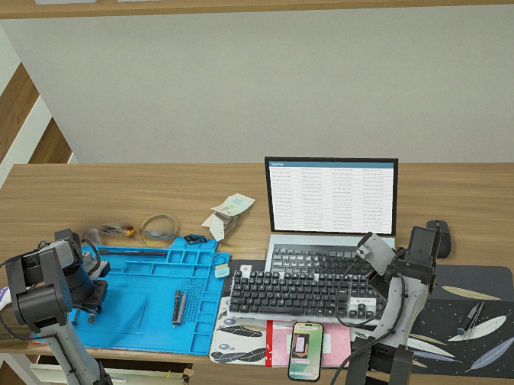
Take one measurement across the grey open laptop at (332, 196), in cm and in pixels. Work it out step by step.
Actual span ≈ 32.0 cm
Opposite edges: (267, 195), (397, 197)
Span in pixels = √((397 - 267)² + (197 - 195)²) = 130 px
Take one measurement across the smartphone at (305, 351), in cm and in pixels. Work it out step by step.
Actual span ≈ 7.5 cm
Opposite edges: (289, 350), (322, 353)
Span in pixels = √((322 - 289)² + (353 - 350)²) = 33 px
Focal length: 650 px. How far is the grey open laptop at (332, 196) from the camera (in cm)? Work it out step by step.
Distance from the camera = focal length × actual span / span in pixels = 650 × 32.0 / 130 = 160.0 cm
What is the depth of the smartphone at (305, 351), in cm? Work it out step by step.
Distance from the camera = focal length × actual span / span in pixels = 650 × 7.5 / 33 = 147.7 cm
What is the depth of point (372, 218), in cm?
163.0
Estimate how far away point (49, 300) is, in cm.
118.0
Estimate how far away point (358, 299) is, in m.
1.532
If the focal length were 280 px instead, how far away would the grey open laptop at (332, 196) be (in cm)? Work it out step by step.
Distance from the camera = focal length × actual span / span in pixels = 280 × 32.0 / 130 = 68.9 cm
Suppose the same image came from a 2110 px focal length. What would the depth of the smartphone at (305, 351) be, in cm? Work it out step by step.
Distance from the camera = focal length × actual span / span in pixels = 2110 × 7.5 / 33 = 479.5 cm
